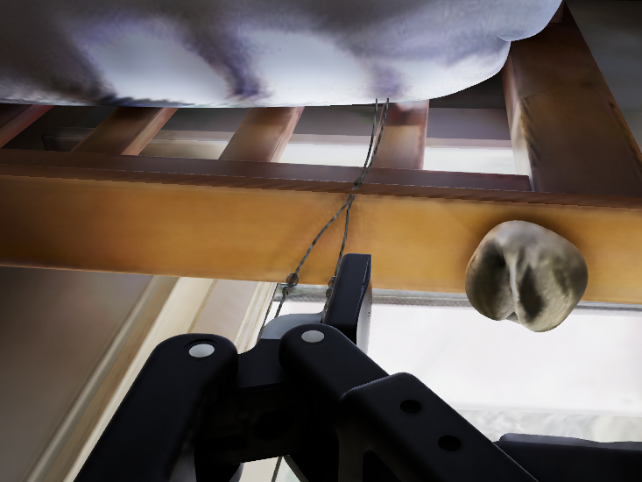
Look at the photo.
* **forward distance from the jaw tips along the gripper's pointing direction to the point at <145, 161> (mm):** 242
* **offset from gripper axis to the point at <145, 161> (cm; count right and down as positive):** (-20.4, 3.9)
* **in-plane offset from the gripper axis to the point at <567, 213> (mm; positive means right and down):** (48, 44)
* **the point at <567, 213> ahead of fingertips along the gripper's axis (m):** 0.175
